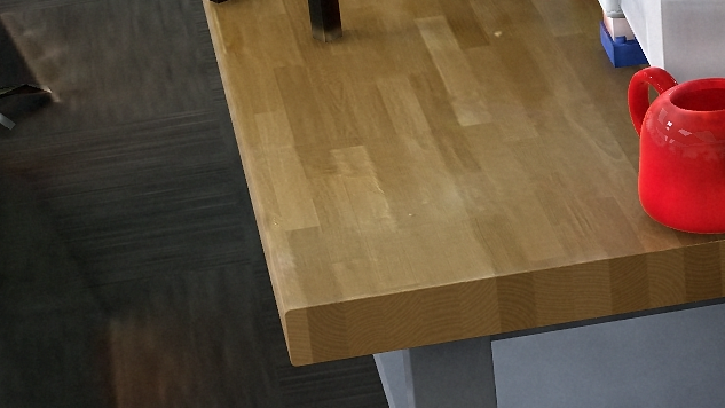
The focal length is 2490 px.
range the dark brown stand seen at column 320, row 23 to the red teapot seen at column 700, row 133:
55 cm.
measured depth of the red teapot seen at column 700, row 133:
174 cm.
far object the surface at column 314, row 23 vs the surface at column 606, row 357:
The surface at column 606, row 357.
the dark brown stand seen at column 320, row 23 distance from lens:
220 cm.
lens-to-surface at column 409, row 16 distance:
225 cm.
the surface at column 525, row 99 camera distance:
204 cm.
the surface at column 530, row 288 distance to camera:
175 cm.
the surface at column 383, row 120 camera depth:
203 cm.
